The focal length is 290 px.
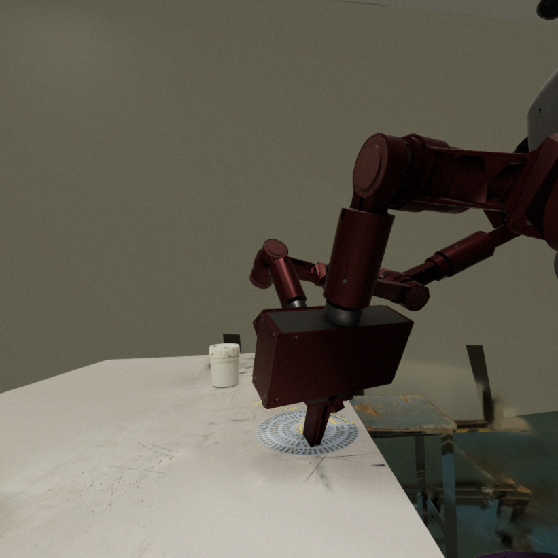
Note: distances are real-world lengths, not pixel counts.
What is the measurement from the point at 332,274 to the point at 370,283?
3.5 cm

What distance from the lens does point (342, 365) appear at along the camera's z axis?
29.1 cm

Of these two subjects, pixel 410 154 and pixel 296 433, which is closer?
pixel 410 154

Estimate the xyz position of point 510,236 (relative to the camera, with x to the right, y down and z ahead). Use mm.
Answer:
(590, -102, 748)

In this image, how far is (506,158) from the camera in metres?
0.175

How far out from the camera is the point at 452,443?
0.872 metres

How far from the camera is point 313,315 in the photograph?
0.961ft

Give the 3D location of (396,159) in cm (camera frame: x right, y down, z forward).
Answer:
(9.0, -8.8, 22.9)

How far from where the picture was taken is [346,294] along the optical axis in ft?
0.870

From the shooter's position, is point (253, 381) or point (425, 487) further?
point (425, 487)

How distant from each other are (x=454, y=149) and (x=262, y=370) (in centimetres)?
23.2

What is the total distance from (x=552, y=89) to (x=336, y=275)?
20.48 inches

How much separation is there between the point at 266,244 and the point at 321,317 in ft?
1.011

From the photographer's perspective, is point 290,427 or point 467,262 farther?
point 467,262

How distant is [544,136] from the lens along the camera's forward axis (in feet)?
1.653

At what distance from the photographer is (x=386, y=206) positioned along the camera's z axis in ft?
0.818

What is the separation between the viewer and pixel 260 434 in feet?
1.243

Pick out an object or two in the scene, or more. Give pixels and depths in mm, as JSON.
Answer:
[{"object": "worn furniture", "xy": [378, 416], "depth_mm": 945}, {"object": "pale blue round disc", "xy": [337, 433], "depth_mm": 370}, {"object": "white jar", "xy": [229, 367], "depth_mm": 617}]
